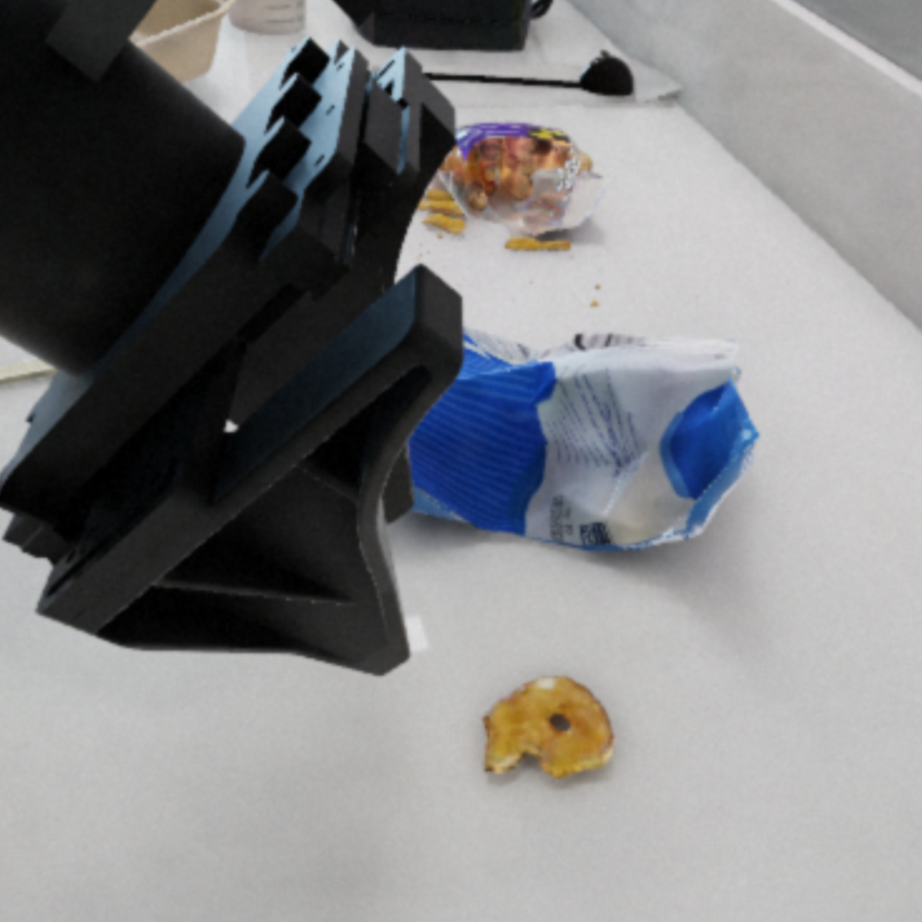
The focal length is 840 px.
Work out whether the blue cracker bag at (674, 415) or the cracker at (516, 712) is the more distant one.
The blue cracker bag

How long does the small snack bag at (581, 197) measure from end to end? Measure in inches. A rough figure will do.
4 inches

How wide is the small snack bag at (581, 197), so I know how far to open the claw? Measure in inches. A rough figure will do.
3 inches

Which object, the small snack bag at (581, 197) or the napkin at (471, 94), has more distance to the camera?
The napkin

